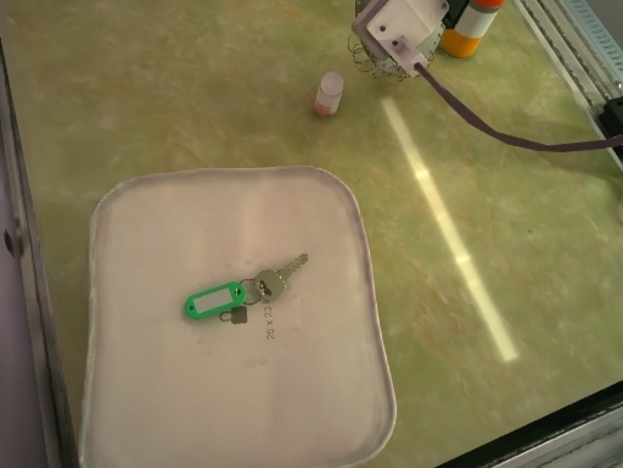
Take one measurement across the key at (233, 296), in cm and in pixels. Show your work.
Physical size ≈ 8.8 cm
Edge pixels: (187, 314), (289, 276)
Size in pixels = √((289 - 187)² + (314 - 276)²) = 109 px
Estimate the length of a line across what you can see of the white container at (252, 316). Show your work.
Physical size ≈ 23.3 cm
Edge pixels: (89, 316), (378, 316)
Size in pixels = 378 - 89 = 289 px
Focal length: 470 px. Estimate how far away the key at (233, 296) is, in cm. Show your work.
Distance = focal length · physical size / size in pixels = 470 · 8.8 / 109 = 37.9 cm
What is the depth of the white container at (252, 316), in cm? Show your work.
Distance = focal length · physical size / size in pixels = 470 · 23.3 / 289 = 37.9 cm
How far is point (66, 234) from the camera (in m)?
0.476
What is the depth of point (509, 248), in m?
0.549
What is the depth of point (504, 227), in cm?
55.9
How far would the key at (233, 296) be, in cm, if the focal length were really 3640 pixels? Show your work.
Distance = focal length · physical size / size in pixels = 3640 · 8.8 / 109 = 293.9 cm
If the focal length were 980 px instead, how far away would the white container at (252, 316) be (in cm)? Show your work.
Distance = focal length · physical size / size in pixels = 980 · 23.3 / 289 = 79.0 cm
